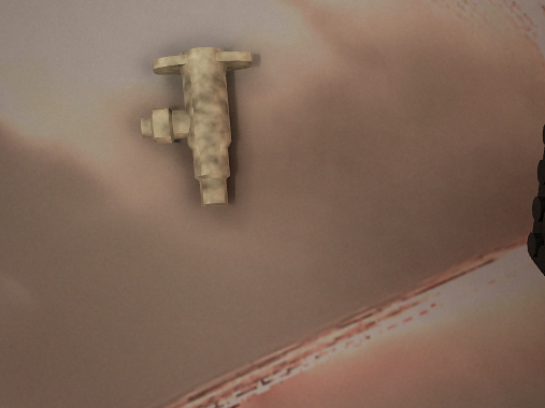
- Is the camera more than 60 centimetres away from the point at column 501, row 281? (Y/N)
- N.
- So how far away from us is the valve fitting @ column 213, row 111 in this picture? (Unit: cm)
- 25.3 centimetres.
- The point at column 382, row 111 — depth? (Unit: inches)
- 10.6 inches.
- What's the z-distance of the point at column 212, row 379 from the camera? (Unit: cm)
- 25.6 centimetres.
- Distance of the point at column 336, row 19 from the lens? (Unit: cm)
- 27.2 centimetres.
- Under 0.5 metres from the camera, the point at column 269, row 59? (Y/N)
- Y.
